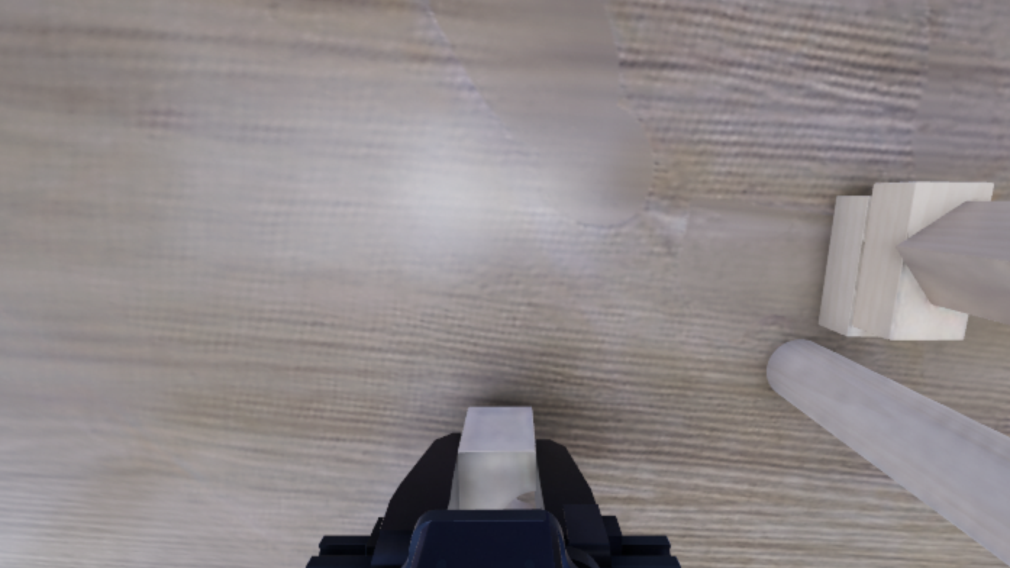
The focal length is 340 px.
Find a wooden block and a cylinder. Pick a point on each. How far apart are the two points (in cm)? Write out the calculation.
Wooden block: at (503, 471), depth ≈ 12.6 cm
Cylinder: at (951, 454), depth ≈ 9.8 cm
Offset across the image ≈ 13.1 cm
Depth offset = 12.6 − 9.8 = 2.8 cm
Total distance = √(offset across the image² + depth offset²) = √(13.1² + 2.8²) = 13.4 cm
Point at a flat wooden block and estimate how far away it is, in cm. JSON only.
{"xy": [910, 312], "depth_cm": 13.1}
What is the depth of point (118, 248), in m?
0.154
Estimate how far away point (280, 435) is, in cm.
16.7
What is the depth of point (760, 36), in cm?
14.5
